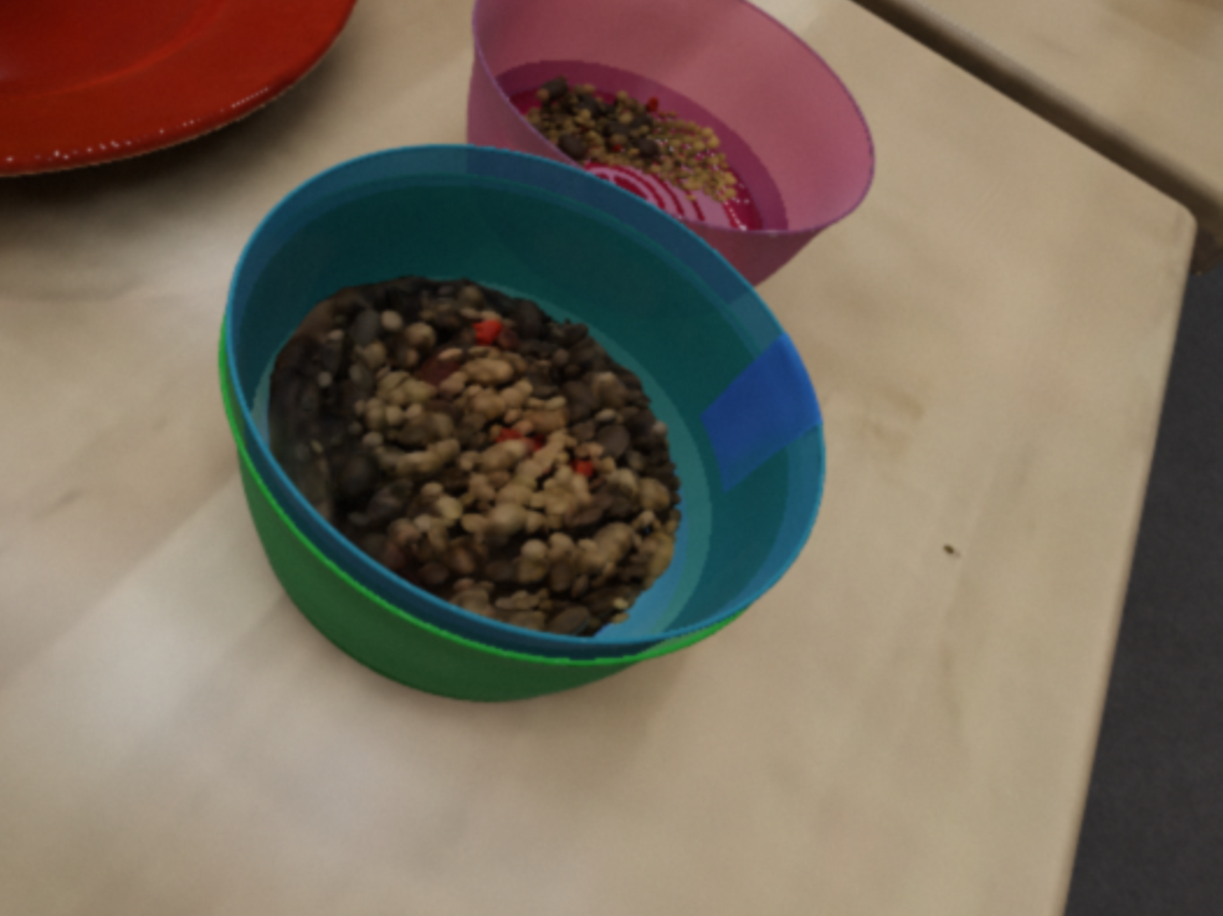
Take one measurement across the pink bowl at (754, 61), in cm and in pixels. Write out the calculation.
Actual span ≈ 12.1 cm
Edges: (474, 4), (862, 199)
Span in pixels = √((862 - 474)² + (199 - 4)²) = 434 px
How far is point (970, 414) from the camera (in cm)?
32.2
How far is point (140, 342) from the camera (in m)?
0.247
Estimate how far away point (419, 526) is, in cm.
21.1
